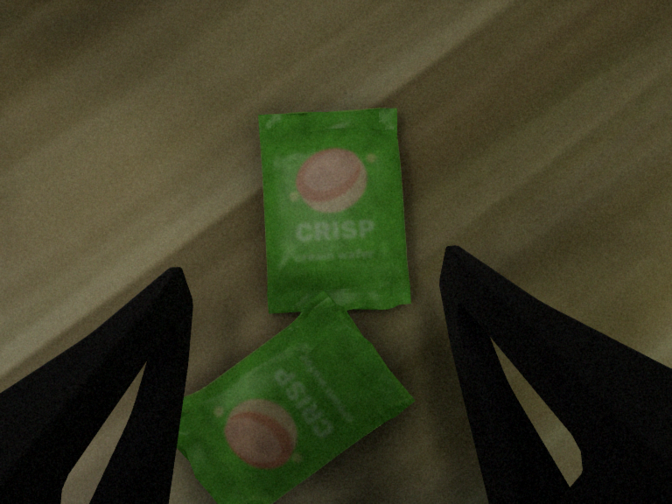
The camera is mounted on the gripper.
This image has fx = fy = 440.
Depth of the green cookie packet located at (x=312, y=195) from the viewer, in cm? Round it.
It's 15 centimetres away.
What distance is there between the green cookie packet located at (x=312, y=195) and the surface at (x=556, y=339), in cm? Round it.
Just about 10 centimetres.
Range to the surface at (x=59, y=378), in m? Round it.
Roughly 0.07 metres.
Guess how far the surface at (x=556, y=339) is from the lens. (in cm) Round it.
Approximately 7 centimetres.
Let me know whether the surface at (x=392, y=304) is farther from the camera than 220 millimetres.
no
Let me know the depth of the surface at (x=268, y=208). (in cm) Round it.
Close to 16 centimetres.
